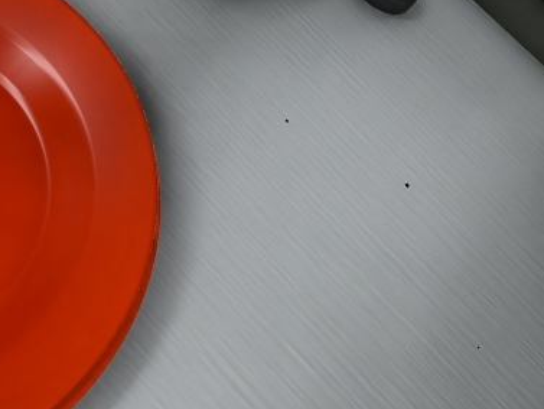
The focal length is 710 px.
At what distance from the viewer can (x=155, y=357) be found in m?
0.350

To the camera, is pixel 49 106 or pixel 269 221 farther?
pixel 269 221

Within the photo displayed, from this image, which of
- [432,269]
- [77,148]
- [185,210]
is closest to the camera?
[77,148]

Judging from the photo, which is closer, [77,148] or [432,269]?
[77,148]

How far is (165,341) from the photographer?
1.160 feet

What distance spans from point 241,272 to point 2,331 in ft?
0.410

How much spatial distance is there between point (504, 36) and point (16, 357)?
1.231 feet

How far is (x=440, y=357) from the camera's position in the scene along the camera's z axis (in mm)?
401

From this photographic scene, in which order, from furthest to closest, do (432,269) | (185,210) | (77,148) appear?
(432,269) → (185,210) → (77,148)

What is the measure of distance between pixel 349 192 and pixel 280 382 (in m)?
0.115

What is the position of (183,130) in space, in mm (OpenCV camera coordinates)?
(-49, -41, 390)

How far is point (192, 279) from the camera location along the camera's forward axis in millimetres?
367

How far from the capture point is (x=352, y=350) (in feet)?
1.264

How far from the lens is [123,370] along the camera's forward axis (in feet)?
1.125

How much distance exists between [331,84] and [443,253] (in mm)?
120

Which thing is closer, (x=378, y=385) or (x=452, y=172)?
(x=378, y=385)

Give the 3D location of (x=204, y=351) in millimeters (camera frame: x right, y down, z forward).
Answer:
(-34, 74, 359)

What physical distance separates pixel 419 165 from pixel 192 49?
0.154m

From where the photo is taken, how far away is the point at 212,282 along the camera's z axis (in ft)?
1.215

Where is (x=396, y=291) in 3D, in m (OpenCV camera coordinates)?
(0.069, 0.048, 0.404)

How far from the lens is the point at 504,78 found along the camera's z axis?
0.478 meters

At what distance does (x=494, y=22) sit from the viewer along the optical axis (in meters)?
0.491
